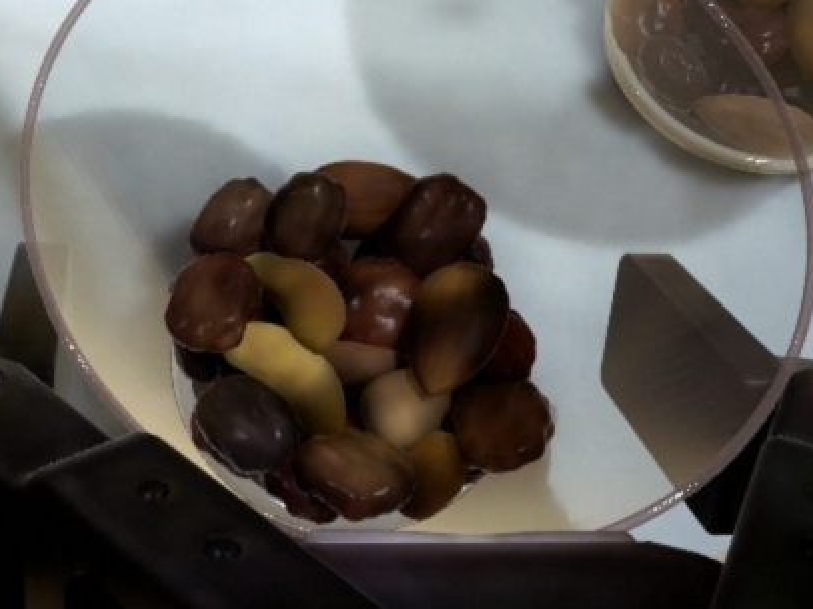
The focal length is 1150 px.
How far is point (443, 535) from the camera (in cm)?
10.1
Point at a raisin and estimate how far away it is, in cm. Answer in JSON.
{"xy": [229, 207], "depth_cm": 17.7}
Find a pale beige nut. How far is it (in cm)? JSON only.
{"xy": [383, 417], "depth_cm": 16.7}
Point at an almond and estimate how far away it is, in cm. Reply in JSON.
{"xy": [455, 305], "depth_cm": 17.1}
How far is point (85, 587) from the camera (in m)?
0.10
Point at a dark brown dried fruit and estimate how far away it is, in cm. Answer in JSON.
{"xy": [439, 241], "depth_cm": 17.8}
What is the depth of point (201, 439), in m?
0.17
